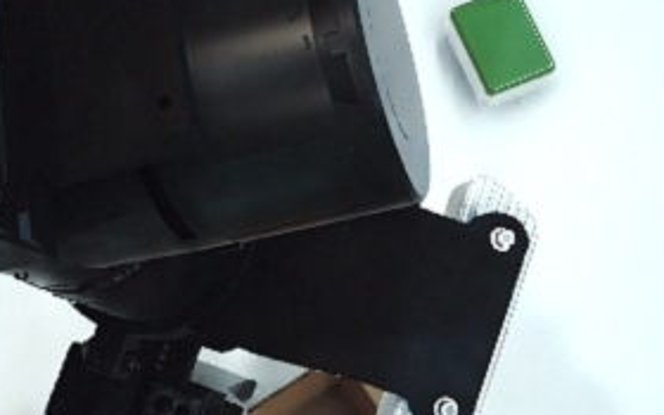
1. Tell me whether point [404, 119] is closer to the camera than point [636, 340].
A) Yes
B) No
A
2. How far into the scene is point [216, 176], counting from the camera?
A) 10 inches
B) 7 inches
A
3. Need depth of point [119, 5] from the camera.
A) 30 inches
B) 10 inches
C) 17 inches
B
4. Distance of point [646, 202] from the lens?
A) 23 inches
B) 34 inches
A
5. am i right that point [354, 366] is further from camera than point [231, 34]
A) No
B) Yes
B
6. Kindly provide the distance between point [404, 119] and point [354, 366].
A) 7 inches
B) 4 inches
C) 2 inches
B
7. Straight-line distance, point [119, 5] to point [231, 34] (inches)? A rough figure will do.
1 inch.
